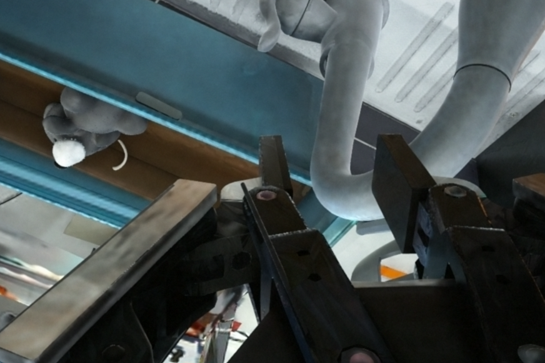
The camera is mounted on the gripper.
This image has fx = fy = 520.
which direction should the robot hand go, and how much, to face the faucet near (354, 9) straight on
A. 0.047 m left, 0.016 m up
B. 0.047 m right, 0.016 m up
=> B
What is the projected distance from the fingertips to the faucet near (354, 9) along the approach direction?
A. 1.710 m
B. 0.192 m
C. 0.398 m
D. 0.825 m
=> B
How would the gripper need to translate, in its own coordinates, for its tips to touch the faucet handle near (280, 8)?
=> 0.000 m left, 0.017 m up, 0.189 m forward.
